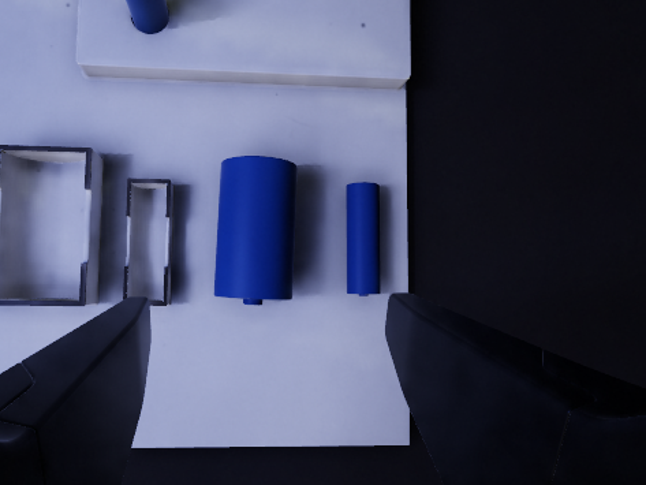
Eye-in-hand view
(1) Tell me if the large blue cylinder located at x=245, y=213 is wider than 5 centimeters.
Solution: no
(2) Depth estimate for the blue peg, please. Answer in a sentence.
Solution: I'd estimate 22.1 centimeters.
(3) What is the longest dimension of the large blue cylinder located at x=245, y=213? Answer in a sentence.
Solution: I'd guess 6.1 centimeters.
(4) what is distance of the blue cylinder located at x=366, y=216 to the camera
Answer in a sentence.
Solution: I'd estimate 22.8 centimeters.
